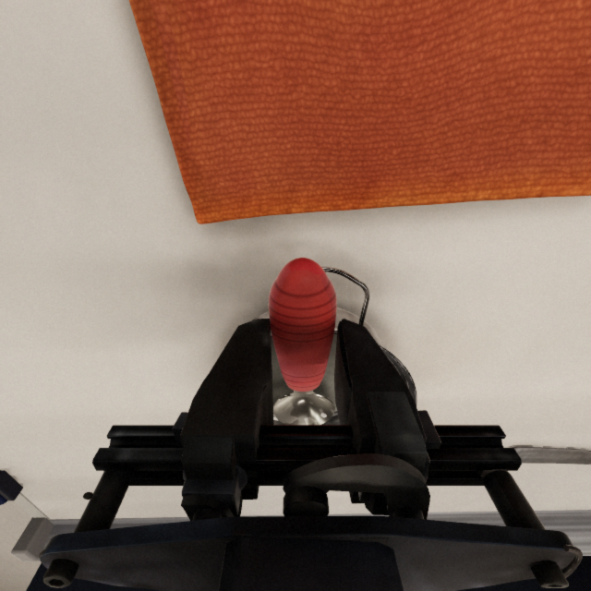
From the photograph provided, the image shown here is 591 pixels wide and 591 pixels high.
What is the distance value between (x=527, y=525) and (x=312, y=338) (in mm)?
68

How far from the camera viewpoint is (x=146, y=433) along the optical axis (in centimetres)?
7.8

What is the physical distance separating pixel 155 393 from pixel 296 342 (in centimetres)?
12.6

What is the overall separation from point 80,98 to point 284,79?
7.1 centimetres

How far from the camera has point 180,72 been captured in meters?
0.094

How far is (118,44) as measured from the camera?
10.0 cm

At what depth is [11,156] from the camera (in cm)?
11.8

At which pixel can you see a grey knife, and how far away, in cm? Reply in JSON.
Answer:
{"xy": [540, 456], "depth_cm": 21.8}

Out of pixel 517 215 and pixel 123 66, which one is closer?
pixel 123 66

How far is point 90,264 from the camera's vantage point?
14.3 centimetres

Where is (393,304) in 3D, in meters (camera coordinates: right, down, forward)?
(0.048, 0.004, 0.153)

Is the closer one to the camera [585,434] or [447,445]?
[447,445]

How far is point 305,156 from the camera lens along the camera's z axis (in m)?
0.109

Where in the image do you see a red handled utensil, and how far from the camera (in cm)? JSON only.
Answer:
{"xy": [307, 346], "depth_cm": 11.2}

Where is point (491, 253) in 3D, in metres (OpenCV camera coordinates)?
(0.086, -0.018, 0.137)

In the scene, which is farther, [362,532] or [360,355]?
[360,355]

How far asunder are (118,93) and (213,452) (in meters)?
0.117

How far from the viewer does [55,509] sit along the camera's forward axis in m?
0.278

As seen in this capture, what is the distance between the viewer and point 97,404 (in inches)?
7.79
